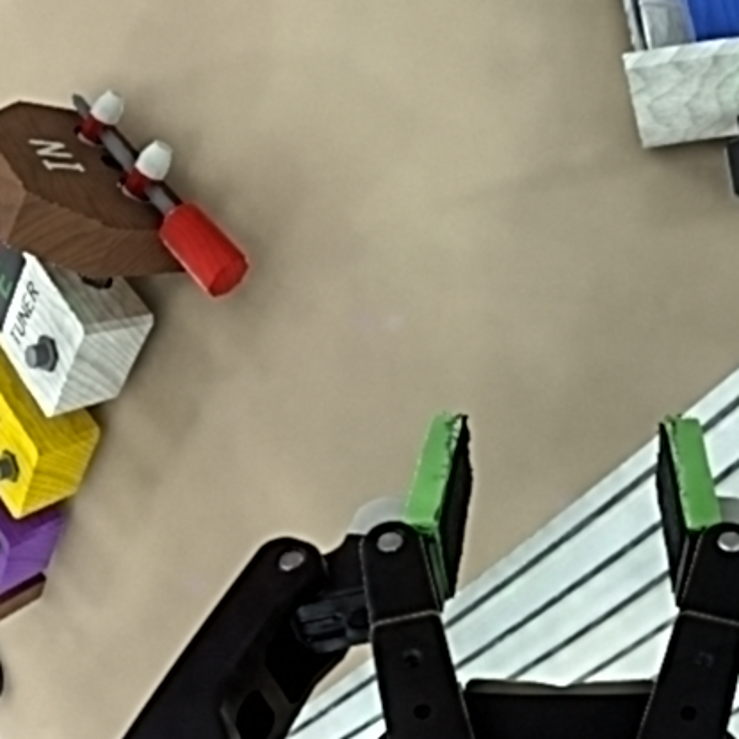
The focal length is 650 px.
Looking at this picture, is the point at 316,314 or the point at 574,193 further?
the point at 316,314

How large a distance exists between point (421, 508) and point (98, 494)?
29.0 cm

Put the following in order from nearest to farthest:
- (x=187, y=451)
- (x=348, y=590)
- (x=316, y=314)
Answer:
(x=348, y=590), (x=316, y=314), (x=187, y=451)

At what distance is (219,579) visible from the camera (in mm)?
324

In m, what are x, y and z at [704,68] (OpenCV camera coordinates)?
(0.068, -0.067, 0.116)

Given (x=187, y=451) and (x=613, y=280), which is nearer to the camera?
(x=613, y=280)

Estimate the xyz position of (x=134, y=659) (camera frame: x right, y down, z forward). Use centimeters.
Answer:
(-16.2, 17.8, 37.6)

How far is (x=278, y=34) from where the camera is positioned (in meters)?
0.264

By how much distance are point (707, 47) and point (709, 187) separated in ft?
0.335

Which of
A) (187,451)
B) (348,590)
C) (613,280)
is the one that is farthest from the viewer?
(187,451)

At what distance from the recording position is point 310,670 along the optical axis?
12.2 cm

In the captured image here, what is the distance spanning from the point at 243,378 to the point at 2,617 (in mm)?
265

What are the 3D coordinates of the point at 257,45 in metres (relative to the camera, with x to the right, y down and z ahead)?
(-0.058, -0.144, 0.269)

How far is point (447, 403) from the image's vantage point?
25.2 cm

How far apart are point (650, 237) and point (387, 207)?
10.2 centimetres

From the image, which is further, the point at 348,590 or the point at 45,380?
the point at 45,380

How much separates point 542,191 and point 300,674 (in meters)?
0.180

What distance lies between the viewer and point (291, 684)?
11.9 centimetres

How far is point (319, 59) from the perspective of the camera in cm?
25.6

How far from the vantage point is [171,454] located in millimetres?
323

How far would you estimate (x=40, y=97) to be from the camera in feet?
1.117

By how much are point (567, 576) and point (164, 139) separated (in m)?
0.349

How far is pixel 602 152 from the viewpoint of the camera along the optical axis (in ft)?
0.696
